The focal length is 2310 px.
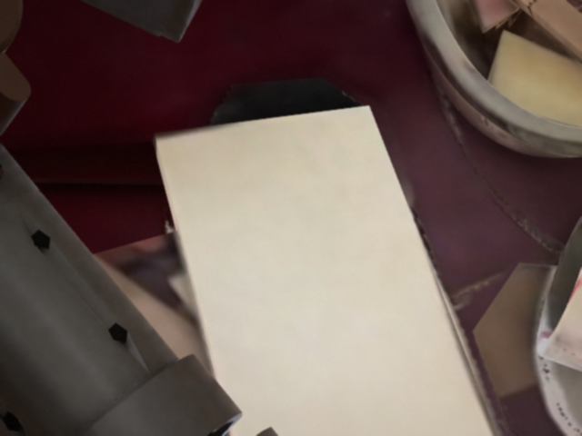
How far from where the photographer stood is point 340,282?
2.979 feet

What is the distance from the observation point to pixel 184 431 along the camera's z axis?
0.52 meters

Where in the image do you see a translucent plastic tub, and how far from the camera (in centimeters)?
(555, 144), 92.7 centimeters

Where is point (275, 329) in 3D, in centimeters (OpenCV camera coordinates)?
(-0.6, 4.3, 89.7)

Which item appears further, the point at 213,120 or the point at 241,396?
the point at 213,120

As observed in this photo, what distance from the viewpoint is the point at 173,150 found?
915 millimetres

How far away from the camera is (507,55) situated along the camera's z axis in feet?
3.15

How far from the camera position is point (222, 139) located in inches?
36.21

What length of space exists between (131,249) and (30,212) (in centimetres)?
36.5

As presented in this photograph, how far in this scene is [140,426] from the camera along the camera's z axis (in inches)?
20.45

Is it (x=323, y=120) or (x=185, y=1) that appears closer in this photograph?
(x=185, y=1)

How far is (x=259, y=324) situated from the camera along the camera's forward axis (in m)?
0.90

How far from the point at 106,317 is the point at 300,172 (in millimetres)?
393

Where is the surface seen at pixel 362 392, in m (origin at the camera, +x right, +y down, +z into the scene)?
(0.028, 0.068, 0.894)

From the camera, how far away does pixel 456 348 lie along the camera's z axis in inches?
35.69

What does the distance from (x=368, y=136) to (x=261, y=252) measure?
2.66 inches

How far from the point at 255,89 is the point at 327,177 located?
6.5 centimetres

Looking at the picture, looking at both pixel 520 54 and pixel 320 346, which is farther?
pixel 520 54
